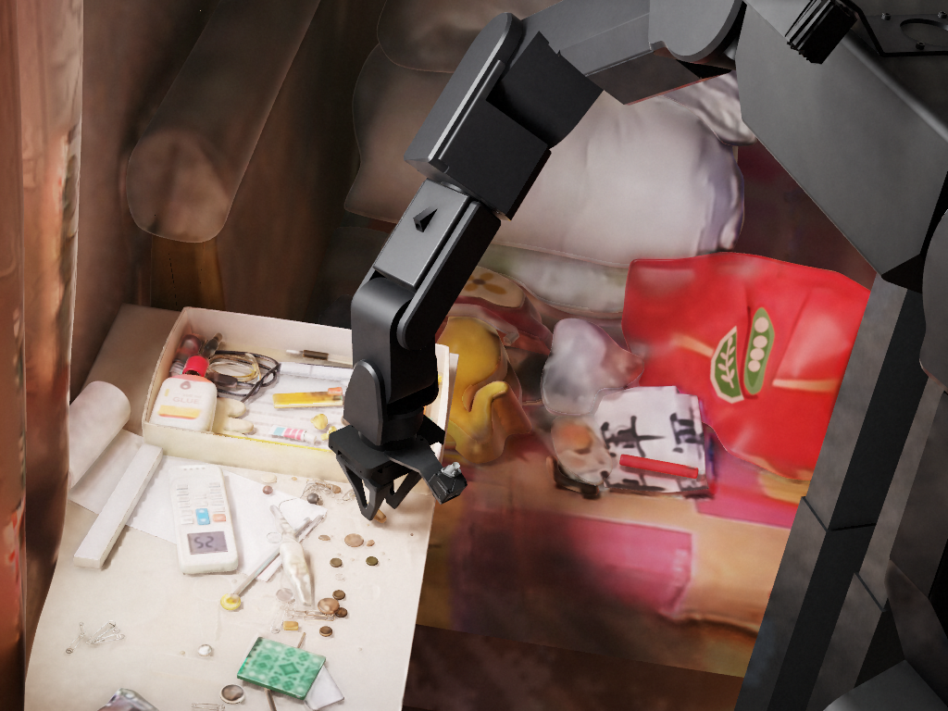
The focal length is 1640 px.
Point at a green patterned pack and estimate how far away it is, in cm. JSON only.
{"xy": [288, 676], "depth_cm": 147.9}
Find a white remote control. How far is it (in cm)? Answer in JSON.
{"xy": [193, 500], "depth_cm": 163.9}
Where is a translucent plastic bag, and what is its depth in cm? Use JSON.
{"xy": [575, 373], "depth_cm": 235.1}
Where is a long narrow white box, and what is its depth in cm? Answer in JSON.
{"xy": [140, 467], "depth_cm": 167.5}
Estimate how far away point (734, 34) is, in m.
1.174
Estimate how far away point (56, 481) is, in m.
1.179
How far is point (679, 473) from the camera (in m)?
2.238
